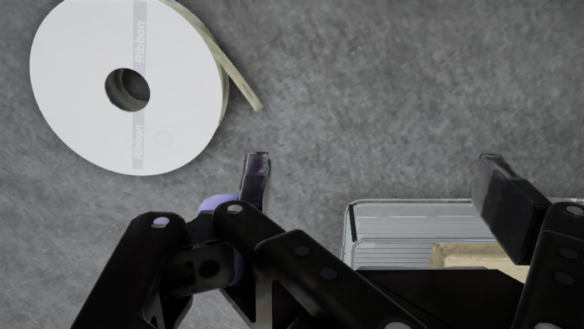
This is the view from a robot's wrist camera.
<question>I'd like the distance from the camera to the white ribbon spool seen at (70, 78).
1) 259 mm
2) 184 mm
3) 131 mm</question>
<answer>2) 184 mm</answer>
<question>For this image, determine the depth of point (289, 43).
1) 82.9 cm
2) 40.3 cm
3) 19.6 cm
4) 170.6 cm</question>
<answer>3) 19.6 cm</answer>
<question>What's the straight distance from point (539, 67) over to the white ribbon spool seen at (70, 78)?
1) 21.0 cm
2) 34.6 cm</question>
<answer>1) 21.0 cm</answer>
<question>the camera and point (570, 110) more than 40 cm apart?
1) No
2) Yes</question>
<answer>1) No</answer>
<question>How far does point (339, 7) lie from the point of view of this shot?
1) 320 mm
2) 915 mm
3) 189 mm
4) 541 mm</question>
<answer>3) 189 mm</answer>
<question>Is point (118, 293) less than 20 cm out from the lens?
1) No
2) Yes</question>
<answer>2) Yes</answer>
